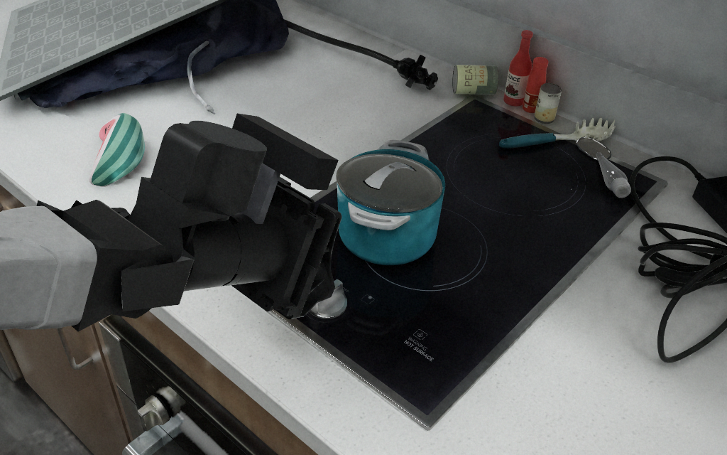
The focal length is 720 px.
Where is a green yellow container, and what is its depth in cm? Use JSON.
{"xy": [488, 82], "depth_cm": 103.8}
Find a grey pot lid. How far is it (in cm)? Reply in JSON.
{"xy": [374, 183], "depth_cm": 73.0}
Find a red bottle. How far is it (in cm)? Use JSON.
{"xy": [517, 89], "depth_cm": 102.3}
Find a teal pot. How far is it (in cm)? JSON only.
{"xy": [383, 237], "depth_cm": 73.7}
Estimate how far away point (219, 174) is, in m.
0.489
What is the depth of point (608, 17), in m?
0.934
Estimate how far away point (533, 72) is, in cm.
99.4
